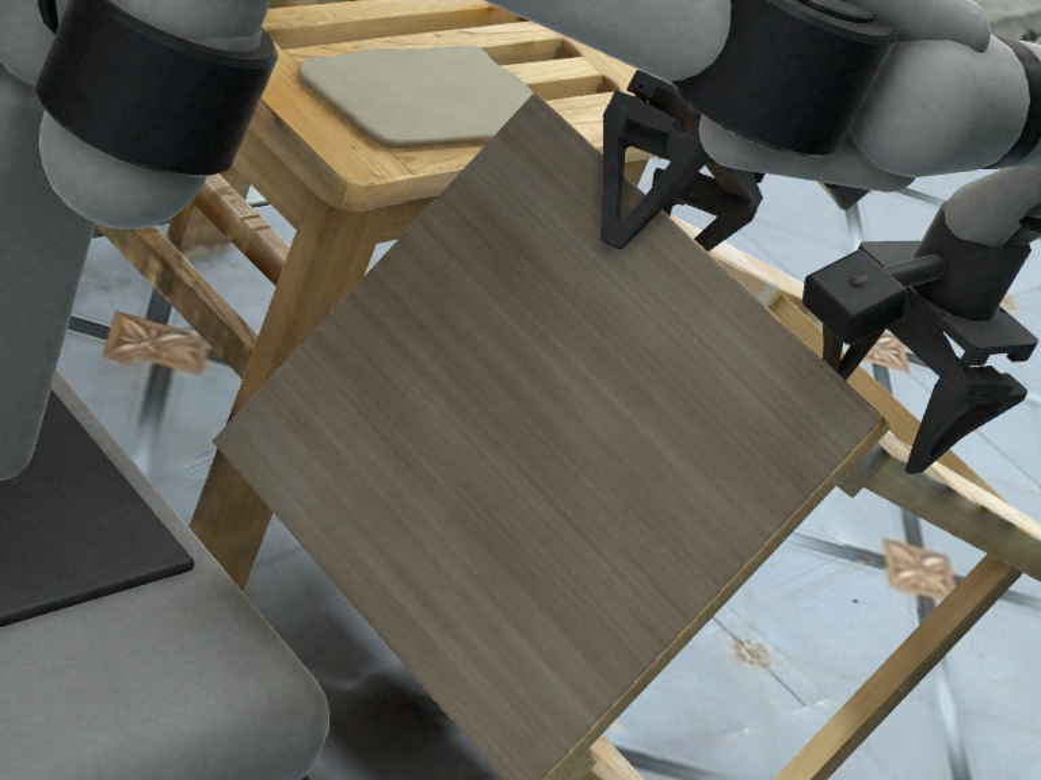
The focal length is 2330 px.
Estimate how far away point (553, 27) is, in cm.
101.9
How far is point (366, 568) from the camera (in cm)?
135.8
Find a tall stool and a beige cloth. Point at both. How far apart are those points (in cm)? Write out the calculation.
Tall stool: at (660, 406), depth ≈ 132.0 cm
Beige cloth: at (458, 98), depth ≈ 163.4 cm
Gap in the image plane ≈ 26.0 cm
Depth gap = 163.4 − 132.0 = 31.4 cm
Distance = √(gap in the image plane² + depth gap²) = √(26.0² + 31.4²) = 40.8 cm
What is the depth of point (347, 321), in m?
1.409
